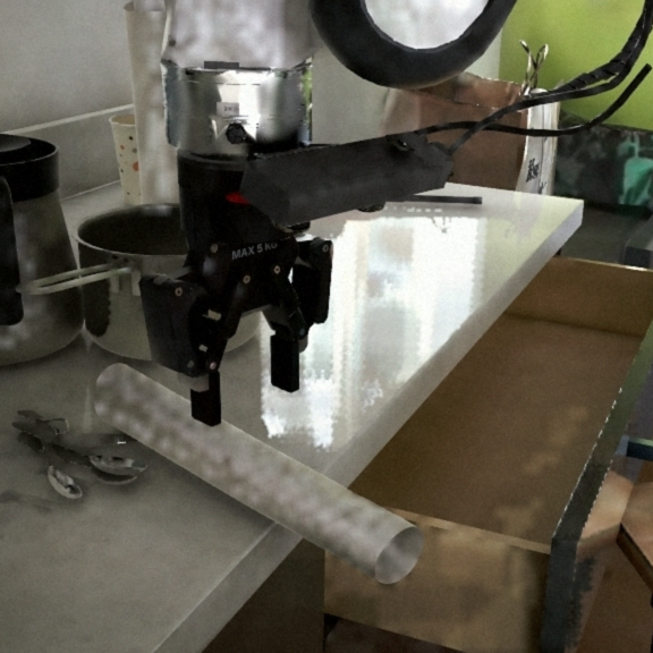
The real width of the whitish cylinder located at 223,448 is roughly 41 mm.
Along the camera's viewing axis, the whitish cylinder located at 223,448 is 687 mm out.
The distance from the camera to the steel measuring spoons is 741 mm.
The steel measuring spoons located at 70,446 and the whitish cylinder located at 223,448 are 131 mm apart.
